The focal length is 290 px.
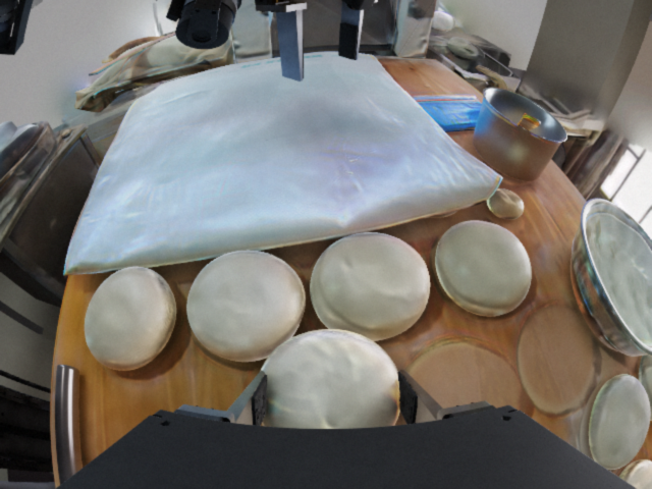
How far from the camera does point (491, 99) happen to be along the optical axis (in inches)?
13.62

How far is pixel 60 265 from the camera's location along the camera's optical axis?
70.2 centimetres

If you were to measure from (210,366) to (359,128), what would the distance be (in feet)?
0.931

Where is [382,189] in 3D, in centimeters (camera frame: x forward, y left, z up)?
(26.5, -5.4, 5.2)

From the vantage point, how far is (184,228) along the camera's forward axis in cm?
24.6

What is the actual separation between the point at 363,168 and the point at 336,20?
0.594 m

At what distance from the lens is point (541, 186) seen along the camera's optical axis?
328 millimetres

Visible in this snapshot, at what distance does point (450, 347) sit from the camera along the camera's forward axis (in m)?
0.211

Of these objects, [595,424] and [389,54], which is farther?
[389,54]

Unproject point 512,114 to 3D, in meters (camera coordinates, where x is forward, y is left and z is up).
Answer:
(0.359, -0.302, 0.210)

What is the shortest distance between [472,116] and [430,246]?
1.029ft

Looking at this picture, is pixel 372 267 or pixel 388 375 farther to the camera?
pixel 372 267

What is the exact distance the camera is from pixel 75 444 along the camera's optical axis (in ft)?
0.444

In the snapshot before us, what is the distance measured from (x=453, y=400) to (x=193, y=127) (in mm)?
429

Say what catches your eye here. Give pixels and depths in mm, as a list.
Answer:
- metal container [521,148]: 291 mm
- white cloth [289,184]: 261 mm
- flattened dough ball [608,399]: 142 mm

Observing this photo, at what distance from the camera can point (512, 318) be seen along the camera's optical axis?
0.222 m

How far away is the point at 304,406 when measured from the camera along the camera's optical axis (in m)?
0.158

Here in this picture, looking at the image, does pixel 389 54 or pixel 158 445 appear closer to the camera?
pixel 158 445
